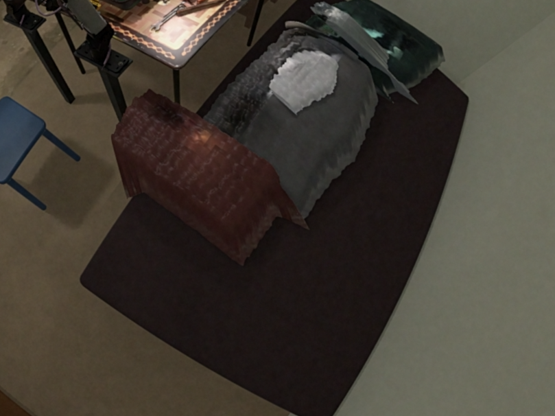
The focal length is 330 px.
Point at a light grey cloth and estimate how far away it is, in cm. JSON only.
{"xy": [302, 71], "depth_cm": 114.2}
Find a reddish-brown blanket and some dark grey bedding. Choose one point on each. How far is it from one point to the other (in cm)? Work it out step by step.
Reddish-brown blanket: at (218, 180), depth ≈ 109.2 cm
Dark grey bedding: at (315, 143), depth ≈ 116.0 cm
Offset in the image plane ≈ 38.6 cm
Depth offset = 116.0 - 109.2 = 6.8 cm
Total distance = sqrt(offset in the image plane^2 + depth offset^2) = sqrt(38.6^2 + 6.8^2) = 39.2 cm
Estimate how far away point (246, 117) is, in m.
1.122
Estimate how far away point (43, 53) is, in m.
1.146
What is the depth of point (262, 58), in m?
1.202
